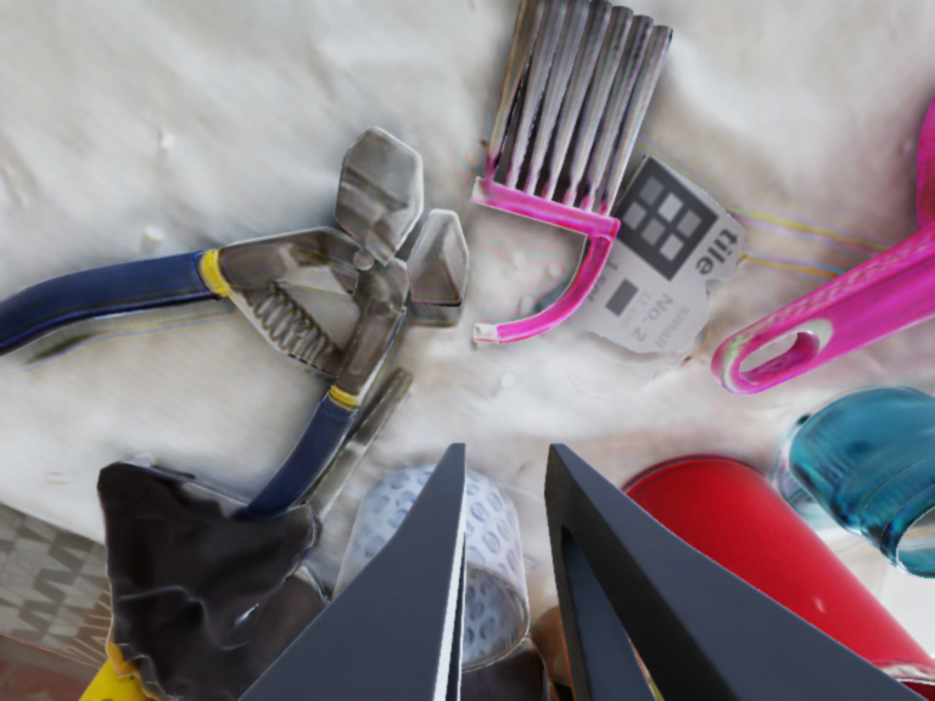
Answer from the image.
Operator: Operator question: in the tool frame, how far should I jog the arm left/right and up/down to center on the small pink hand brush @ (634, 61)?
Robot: Right by 4.0 cm, then up by 8.0 cm.
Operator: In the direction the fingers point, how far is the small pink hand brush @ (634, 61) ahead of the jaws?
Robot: 7.7 cm.
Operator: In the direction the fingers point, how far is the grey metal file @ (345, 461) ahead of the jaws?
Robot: 8.1 cm.
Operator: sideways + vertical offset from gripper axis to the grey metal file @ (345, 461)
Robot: Left by 6.6 cm, then down by 7.5 cm.
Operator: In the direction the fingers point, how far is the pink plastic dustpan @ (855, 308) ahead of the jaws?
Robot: 5.7 cm.
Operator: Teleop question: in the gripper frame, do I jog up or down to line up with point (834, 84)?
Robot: Up.
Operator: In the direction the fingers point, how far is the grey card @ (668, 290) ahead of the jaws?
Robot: 8.4 cm.
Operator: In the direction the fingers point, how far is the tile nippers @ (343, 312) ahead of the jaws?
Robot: 7.6 cm.
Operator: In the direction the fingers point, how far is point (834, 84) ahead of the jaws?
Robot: 9.0 cm.
